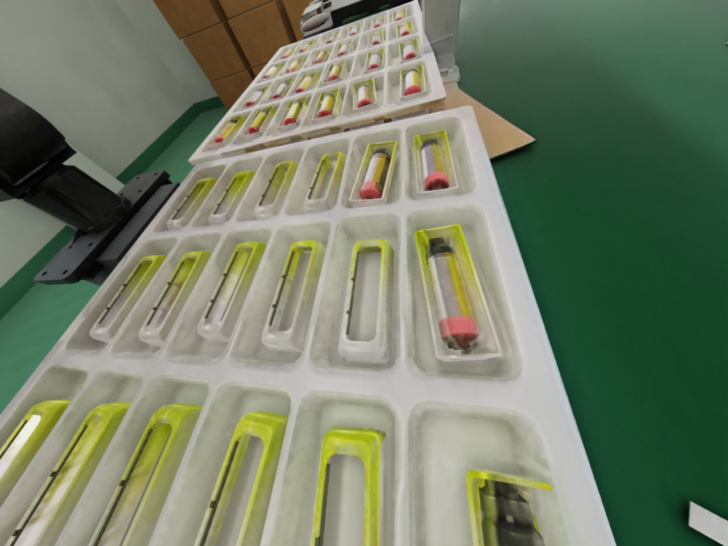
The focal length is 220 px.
The distance from the camera to the battery case located at (x=498, y=494) comes out to 77 millimeters.
The yellow-green plastic case located at (x=375, y=483) and the battery case located at (x=498, y=494) sit about 44 millimeters from each other.
Looking at the surface at (x=135, y=435) and the yellow-green plastic case located at (x=375, y=483), the one further back is the surface at (x=135, y=435).
How much farther the surface at (x=370, y=264) is than the surface at (x=265, y=340) from the camera: 29 millimeters.
The surface at (x=85, y=247) sits 269 millimeters from the camera.
Looking at the surface at (x=115, y=357) and the surface at (x=303, y=533), the one further back is the surface at (x=115, y=357).
Along the camera's viewing axis, the surface at (x=491, y=180) is 143 millimeters out.
